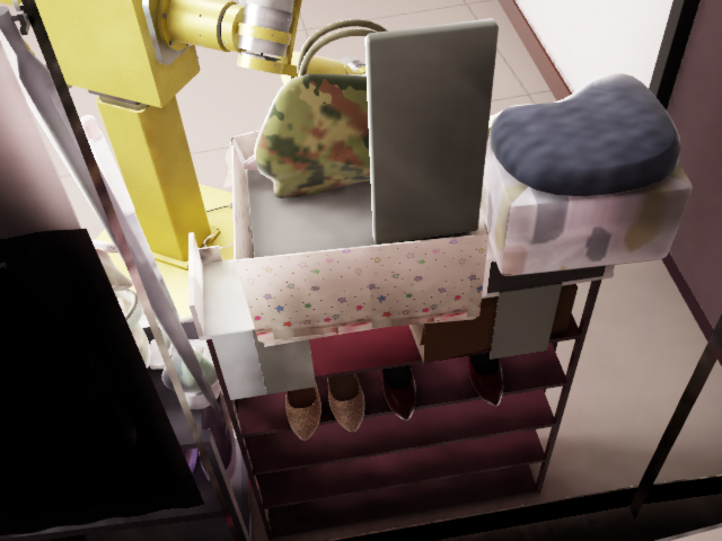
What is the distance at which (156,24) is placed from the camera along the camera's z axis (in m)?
1.555

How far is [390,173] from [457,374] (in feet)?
2.232

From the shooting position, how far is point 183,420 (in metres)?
1.489

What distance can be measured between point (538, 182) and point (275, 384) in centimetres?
62.3

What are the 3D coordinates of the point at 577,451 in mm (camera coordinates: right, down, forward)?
(579, 485, 2024)

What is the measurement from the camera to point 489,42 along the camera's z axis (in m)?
0.920

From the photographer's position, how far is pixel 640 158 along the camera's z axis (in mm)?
1093

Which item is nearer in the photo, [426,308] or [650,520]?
[426,308]

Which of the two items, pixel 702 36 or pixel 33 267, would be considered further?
pixel 702 36

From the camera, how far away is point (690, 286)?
2379mm

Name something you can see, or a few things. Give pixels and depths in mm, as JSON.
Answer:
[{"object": "dark blue cloth", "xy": [595, 159], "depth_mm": 1092}, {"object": "dark red shoe", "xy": [405, 392], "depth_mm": 1534}, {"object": "white dotted fabric basket", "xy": [363, 273], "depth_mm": 1161}, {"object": "camouflage bag", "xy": [315, 107], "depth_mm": 1069}, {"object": "glitter shoe", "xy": [345, 407], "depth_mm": 1517}]

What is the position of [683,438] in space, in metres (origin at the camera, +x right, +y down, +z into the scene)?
(0.869, 0.455, 2.036)

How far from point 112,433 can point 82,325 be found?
28.9 cm

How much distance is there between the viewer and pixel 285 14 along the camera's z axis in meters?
1.509

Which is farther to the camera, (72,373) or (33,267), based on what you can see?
(72,373)

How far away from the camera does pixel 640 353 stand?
87.92 inches

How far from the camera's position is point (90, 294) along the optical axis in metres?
1.078

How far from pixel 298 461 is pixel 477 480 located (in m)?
0.548
